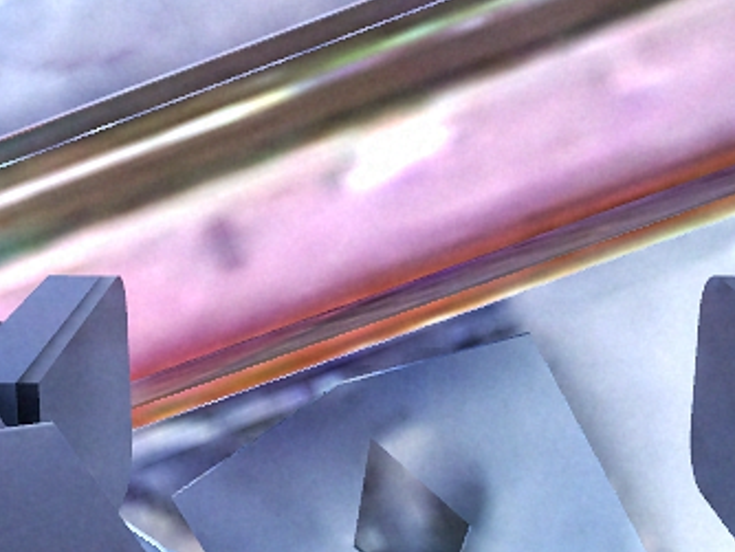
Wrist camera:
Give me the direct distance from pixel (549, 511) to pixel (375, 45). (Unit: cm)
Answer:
9.7 cm.
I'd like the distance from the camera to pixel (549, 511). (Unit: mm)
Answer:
254 mm.
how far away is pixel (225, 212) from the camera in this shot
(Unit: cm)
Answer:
24.1 cm.
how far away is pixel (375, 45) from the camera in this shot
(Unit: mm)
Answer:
236 mm.
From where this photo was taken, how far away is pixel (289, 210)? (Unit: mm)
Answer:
242 mm.
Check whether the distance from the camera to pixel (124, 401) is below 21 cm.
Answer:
Yep.
